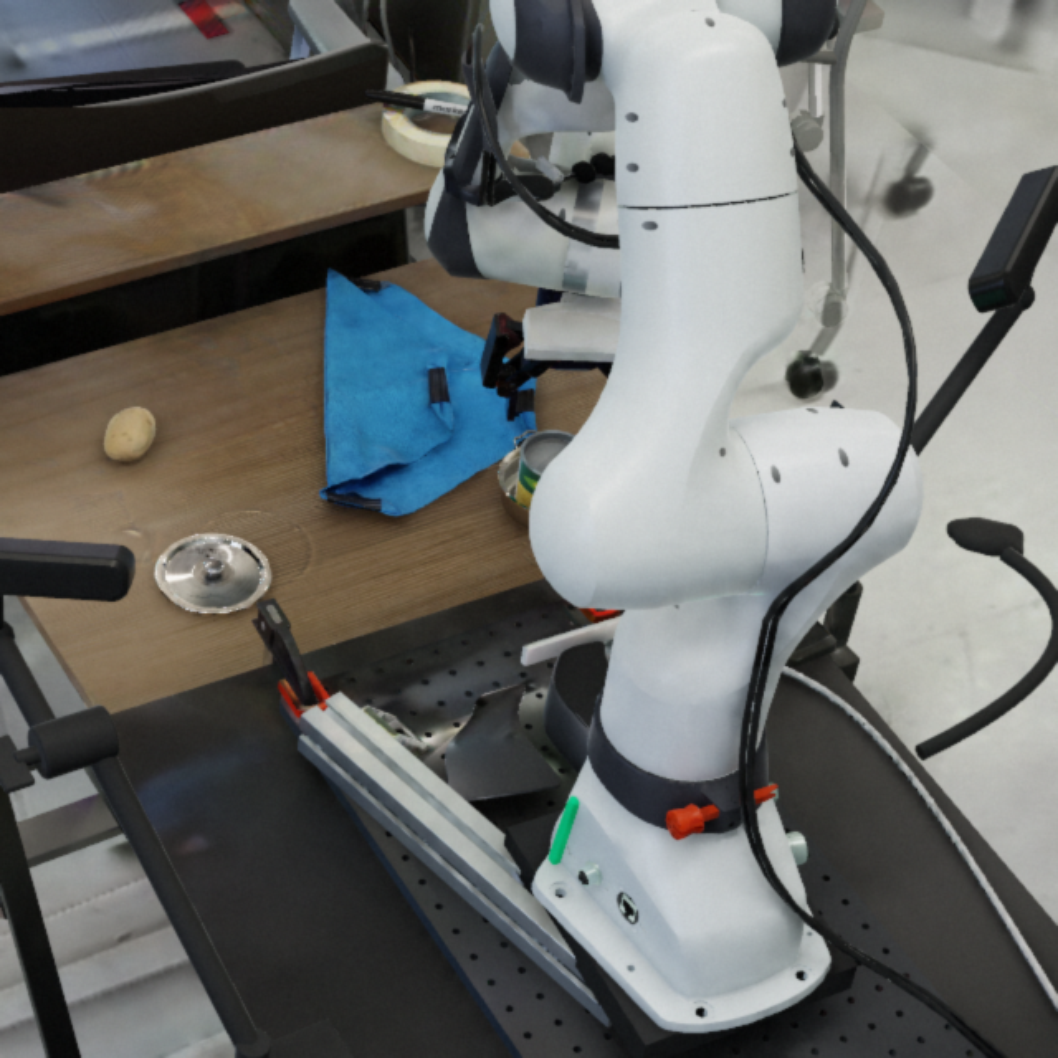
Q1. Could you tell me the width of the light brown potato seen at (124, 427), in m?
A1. 0.04

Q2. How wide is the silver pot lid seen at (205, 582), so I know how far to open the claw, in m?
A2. 0.10

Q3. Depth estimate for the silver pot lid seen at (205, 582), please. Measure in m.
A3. 2.16

